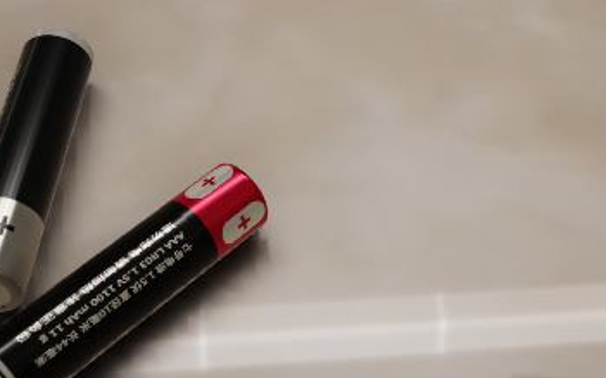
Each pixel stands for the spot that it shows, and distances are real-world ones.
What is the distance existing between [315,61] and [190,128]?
0.92 inches

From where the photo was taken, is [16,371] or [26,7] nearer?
[16,371]

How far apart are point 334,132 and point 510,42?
0.116ft

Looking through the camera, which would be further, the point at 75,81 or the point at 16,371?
the point at 75,81

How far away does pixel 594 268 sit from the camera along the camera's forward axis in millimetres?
159

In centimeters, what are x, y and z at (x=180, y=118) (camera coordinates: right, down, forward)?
(-1.8, -1.0, 17.2)

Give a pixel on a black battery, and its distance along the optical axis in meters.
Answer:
(230, 195), 0.151 meters

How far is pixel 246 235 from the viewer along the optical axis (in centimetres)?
15.4

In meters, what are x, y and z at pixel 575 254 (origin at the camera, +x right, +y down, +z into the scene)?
(0.038, 0.009, 0.160)

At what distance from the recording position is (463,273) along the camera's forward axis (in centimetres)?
15.7

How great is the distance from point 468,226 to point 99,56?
6.2 centimetres

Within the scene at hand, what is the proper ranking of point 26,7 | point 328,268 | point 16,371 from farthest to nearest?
point 26,7 > point 328,268 > point 16,371

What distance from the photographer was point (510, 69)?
0.18m

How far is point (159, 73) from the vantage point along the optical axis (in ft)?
0.58

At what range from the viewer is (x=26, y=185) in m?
0.15

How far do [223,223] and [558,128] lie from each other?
5.6 centimetres

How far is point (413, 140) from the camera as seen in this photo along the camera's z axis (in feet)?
0.56

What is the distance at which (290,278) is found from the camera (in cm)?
15.6
